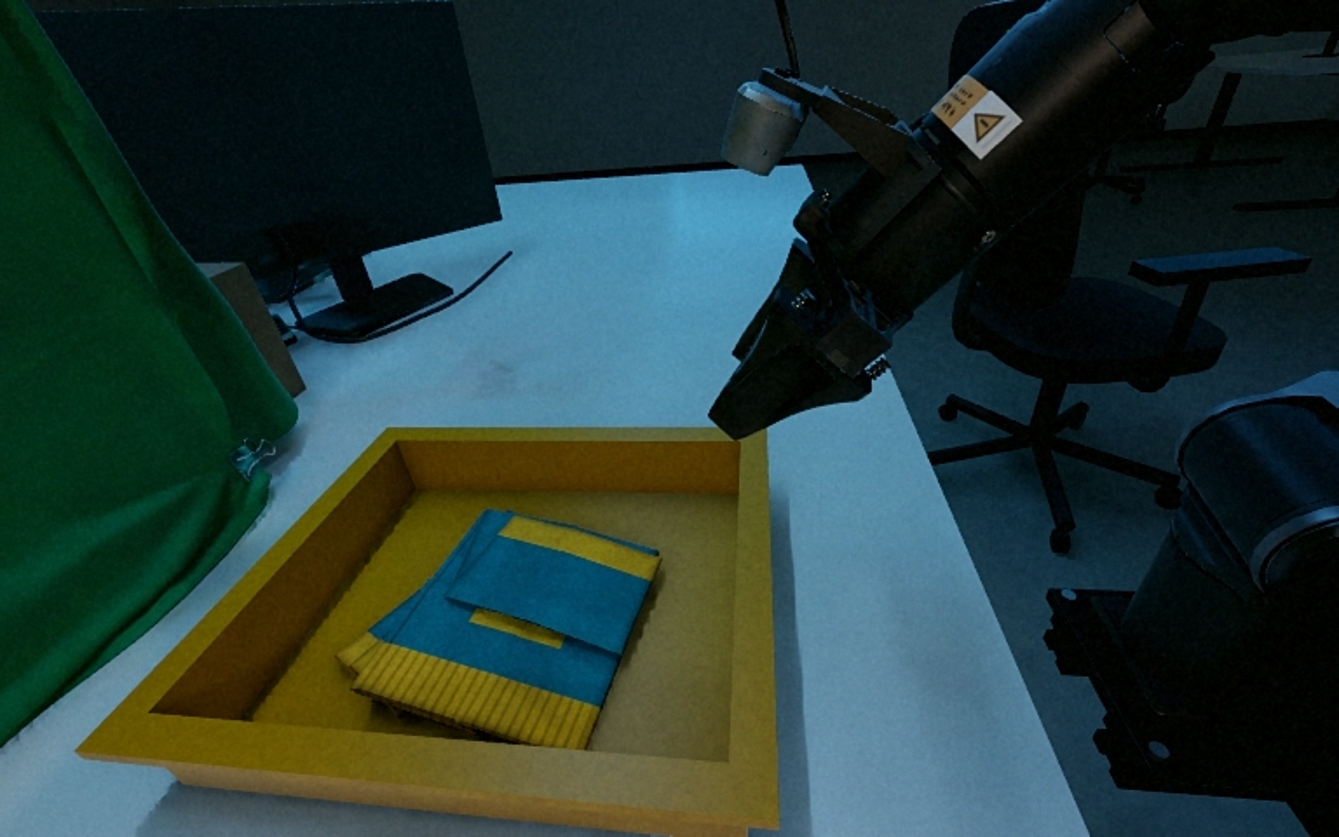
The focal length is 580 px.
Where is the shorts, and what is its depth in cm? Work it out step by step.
Position in the image: (530, 647)
Edges: (461, 730), (526, 516)
Apparent span = √((526 − 461)² + (730 − 516)²) = 224 px
True span ≈ 15.7 cm
Distance = focal length × true span ÷ apparent span = 580 × 15.7 ÷ 224 = 40.7 cm
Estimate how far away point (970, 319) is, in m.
1.427
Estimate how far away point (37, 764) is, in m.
0.354
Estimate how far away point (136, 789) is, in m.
0.337
